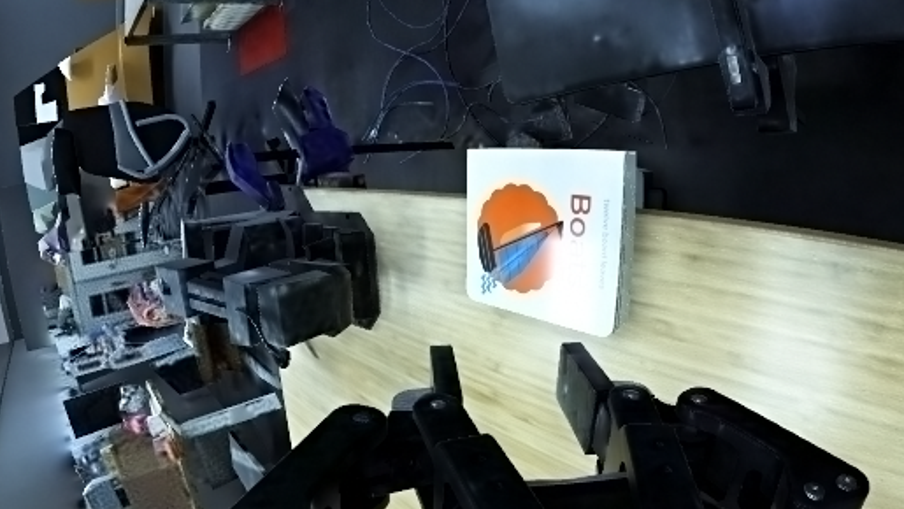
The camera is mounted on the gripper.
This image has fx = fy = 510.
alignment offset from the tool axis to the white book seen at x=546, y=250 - 3.7 cm to the right, 2.1 cm up
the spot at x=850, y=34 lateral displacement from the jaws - 17.1 cm to the right
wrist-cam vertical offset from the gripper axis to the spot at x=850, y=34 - 14.3 cm up
